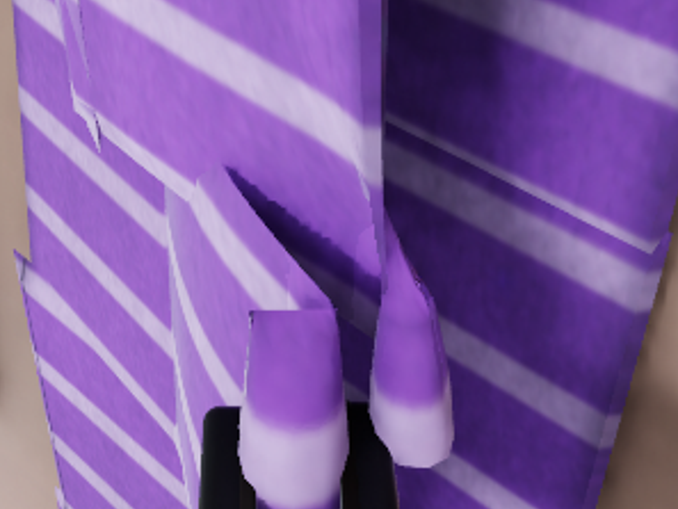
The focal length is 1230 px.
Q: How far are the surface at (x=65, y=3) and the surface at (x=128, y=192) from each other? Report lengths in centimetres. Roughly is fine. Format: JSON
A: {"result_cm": 5}
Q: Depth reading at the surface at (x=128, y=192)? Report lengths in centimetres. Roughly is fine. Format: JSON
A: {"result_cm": 22}
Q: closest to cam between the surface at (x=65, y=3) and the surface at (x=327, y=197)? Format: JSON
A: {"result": "surface at (x=327, y=197)"}
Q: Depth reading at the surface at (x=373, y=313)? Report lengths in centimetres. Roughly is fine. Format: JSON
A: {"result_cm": 15}
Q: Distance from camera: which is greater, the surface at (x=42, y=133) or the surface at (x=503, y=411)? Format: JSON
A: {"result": "surface at (x=42, y=133)"}
